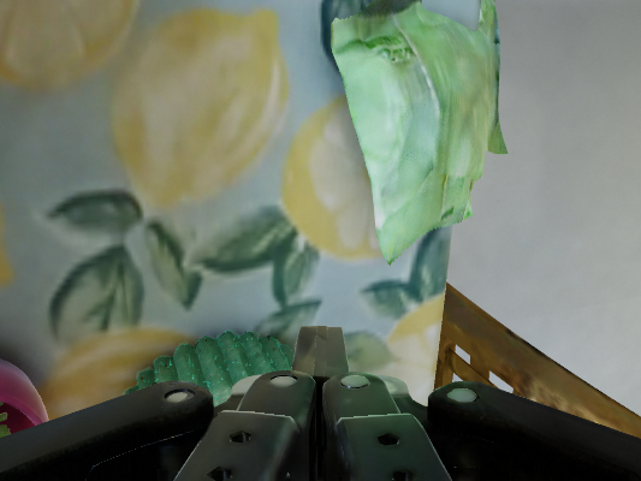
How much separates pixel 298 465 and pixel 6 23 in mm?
181

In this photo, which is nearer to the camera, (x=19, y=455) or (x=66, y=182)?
(x=19, y=455)

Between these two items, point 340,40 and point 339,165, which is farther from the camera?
point 339,165

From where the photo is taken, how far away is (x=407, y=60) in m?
0.235

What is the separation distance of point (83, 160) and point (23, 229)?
0.034 metres

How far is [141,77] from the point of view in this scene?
0.722ft

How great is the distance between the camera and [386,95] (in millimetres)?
236

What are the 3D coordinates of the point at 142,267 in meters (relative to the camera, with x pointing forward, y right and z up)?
(0.248, -0.072, -0.011)

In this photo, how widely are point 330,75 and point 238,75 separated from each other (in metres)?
0.038

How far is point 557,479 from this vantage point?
0.086 meters

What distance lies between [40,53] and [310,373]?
0.154 metres

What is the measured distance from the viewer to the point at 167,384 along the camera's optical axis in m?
0.109

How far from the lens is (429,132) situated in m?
0.237

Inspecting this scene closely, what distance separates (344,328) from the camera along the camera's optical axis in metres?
0.298

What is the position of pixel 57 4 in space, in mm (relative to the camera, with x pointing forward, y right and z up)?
(202, -87, 78)

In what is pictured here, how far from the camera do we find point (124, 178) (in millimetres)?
231

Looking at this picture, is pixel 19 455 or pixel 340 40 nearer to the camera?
pixel 19 455
